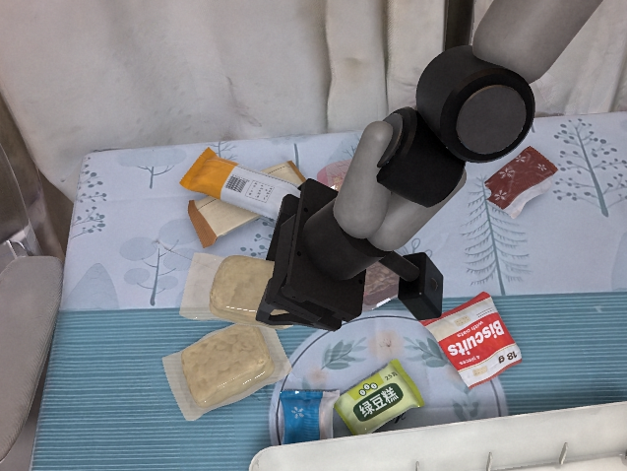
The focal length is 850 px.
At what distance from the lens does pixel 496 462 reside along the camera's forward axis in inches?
27.90

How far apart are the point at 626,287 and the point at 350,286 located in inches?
12.55

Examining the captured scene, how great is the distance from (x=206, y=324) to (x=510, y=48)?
0.427 metres

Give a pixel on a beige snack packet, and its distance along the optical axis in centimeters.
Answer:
[212, 217], 88.5 centimeters

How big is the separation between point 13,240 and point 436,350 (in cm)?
48.9

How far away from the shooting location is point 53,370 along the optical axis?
806 millimetres

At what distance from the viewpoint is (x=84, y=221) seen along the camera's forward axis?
35.87 inches

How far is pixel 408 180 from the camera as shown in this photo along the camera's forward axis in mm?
576

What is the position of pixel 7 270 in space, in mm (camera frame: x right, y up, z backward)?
(-315, -36, -872)

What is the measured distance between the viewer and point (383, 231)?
0.603 m

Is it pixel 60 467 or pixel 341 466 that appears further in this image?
pixel 60 467

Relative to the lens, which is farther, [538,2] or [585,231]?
[585,231]

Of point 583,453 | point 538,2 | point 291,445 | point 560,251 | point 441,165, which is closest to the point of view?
point 538,2

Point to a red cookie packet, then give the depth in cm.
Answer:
(466, 348), 78.1 cm

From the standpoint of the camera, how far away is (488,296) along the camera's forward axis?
815mm

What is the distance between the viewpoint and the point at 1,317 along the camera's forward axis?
827mm

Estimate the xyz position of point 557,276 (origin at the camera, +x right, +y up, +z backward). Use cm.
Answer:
(23.8, -4.0, -82.8)

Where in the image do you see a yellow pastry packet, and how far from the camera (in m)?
(214, 285), 0.714 m

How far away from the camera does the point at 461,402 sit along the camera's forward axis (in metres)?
0.757

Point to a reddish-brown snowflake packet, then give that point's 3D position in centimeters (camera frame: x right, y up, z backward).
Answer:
(508,189), at (20.3, 4.8, -88.6)

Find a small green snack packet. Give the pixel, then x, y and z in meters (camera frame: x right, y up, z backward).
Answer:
[360,407], at (0.041, -0.150, -0.742)

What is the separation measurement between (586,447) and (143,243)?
1.556ft
